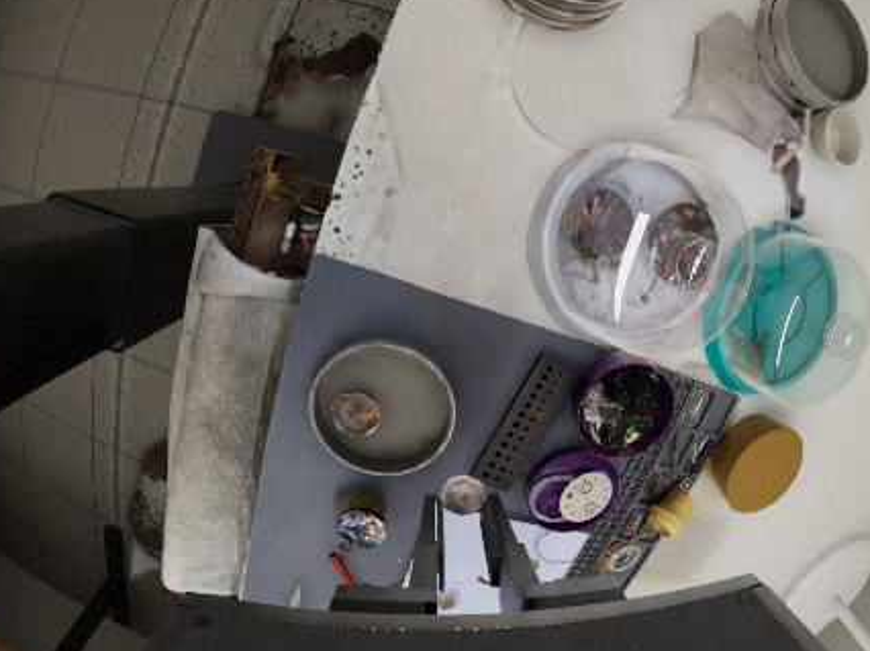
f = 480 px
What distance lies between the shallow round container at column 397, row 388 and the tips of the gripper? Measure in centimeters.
6.9 cm, roughly.
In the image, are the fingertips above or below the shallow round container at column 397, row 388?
The fingertips appear below the shallow round container at column 397, row 388 in the image.
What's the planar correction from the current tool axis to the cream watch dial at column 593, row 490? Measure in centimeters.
The gripper should go 7.5 cm right and 2.1 cm down.
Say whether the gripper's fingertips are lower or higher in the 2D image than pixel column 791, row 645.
The gripper's fingertips are higher in the 2D image.
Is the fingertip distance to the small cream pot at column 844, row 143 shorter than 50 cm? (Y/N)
Y.
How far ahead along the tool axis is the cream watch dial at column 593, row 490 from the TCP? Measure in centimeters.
Estimated 5.0 cm.
